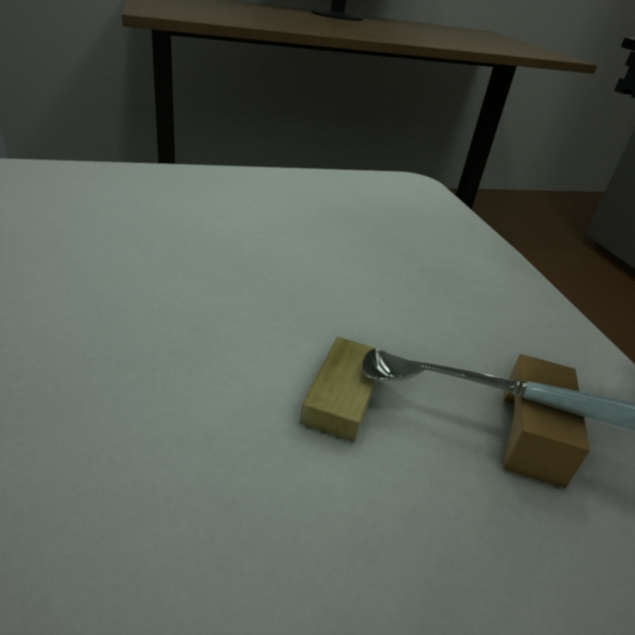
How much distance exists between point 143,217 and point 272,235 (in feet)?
0.33

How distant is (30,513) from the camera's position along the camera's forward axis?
197 millimetres

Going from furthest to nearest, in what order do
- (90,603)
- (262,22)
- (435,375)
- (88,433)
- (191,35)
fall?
(191,35)
(262,22)
(435,375)
(88,433)
(90,603)

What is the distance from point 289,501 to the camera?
21.5cm

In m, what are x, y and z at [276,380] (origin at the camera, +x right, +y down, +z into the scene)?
(-0.021, 0.033, 0.274)

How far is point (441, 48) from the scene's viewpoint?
1.58m

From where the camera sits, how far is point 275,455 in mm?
234

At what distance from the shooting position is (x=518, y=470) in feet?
0.79

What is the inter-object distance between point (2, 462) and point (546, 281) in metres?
0.37

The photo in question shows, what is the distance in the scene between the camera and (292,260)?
38.0 centimetres

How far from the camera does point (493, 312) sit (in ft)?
1.17

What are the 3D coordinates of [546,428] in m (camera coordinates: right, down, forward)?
(0.101, 0.049, 0.231)

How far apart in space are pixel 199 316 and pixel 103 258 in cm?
9.2

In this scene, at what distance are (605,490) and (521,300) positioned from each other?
6.42 inches

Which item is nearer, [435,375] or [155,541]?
[155,541]

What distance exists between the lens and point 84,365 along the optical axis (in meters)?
0.27
